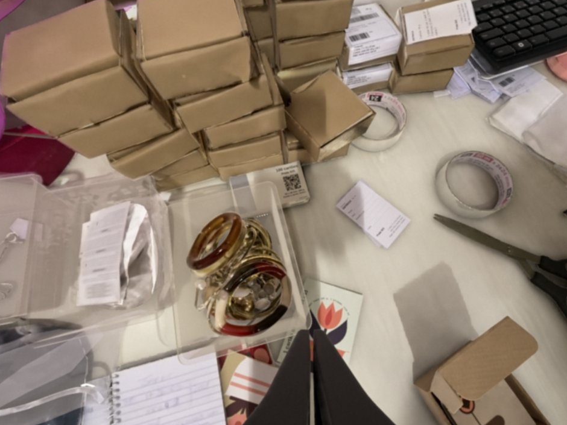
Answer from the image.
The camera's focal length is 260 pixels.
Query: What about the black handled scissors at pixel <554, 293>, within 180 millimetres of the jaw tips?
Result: nope
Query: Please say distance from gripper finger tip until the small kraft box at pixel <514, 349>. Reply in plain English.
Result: Around 181 millimetres, I'd say.
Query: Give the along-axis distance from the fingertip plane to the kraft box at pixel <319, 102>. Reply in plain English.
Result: About 250 millimetres.
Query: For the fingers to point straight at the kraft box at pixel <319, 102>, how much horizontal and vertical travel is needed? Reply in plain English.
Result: Go 16 millimetres to the right and 100 millimetres up.
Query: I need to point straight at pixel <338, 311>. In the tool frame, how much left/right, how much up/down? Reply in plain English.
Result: The in-plane displacement from the gripper axis to pixel <338, 311> amounts to 36 millimetres to the right and 118 millimetres down.
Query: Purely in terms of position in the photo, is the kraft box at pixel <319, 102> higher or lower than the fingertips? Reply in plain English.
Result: In the photo, the kraft box at pixel <319, 102> appears higher than the fingertips.
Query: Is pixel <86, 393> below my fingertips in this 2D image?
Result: Yep.
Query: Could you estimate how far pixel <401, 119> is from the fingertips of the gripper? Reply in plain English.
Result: 347 millimetres in a straight line.
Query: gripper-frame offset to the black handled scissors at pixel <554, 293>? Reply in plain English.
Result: The TCP reaches the black handled scissors at pixel <554, 293> after a tool-frame translation of 268 millimetres to the right, 98 millimetres down and 176 millimetres forward.
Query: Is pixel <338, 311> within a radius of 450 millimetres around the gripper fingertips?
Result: yep
